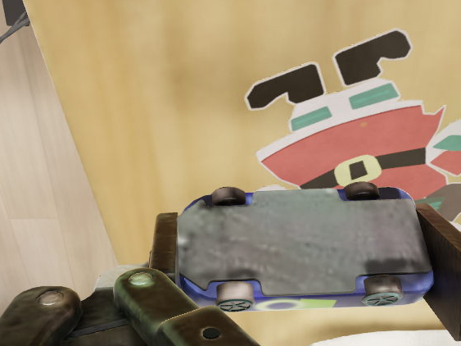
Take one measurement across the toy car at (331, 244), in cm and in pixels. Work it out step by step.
Physical size ~ 6.6 cm
Opposite edges: (178, 251), (424, 241)
Size in pixels = sqrt((424 - 178)**2 + (251 - 241)**2) = 246 px
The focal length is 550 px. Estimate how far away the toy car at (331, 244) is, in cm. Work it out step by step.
Distance from the camera = focal length * physical size / size in pixels = 550 * 6.6 / 246 = 14.8 cm
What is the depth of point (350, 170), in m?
0.19
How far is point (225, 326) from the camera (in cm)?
9.3
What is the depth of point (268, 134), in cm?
17.8
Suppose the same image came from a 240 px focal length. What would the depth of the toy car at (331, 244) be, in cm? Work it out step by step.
Distance from the camera = focal length * physical size / size in pixels = 240 * 6.6 / 246 = 6.4 cm
